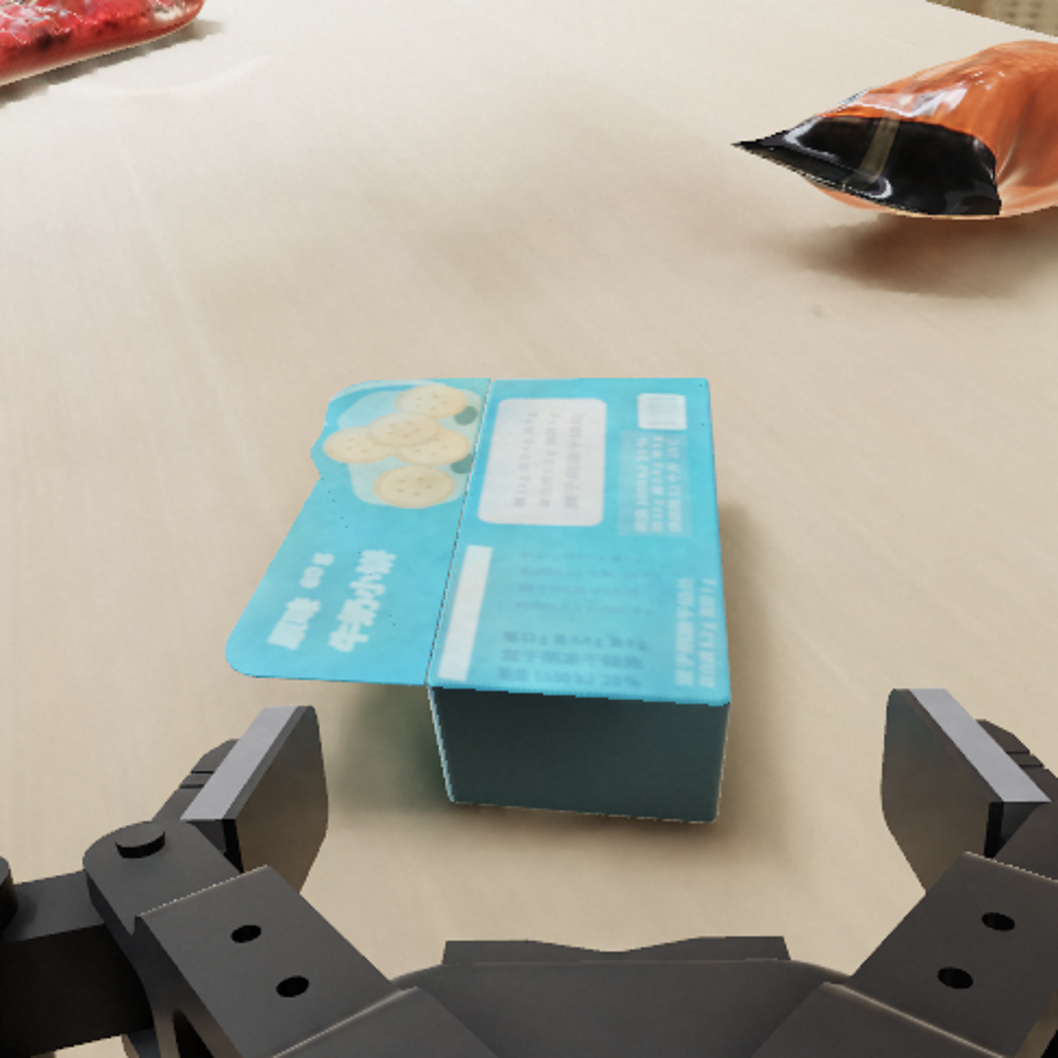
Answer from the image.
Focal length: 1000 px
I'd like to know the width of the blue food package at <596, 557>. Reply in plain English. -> The real width of the blue food package at <596, 557> is roughly 10 centimetres.
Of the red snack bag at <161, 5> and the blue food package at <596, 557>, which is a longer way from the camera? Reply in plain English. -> Between the red snack bag at <161, 5> and the blue food package at <596, 557>, the more distant from the lens is the red snack bag.
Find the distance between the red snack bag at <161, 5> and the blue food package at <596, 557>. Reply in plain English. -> The direct distance between the red snack bag at <161, 5> and the blue food package at <596, 557> works out to 72 centimetres.
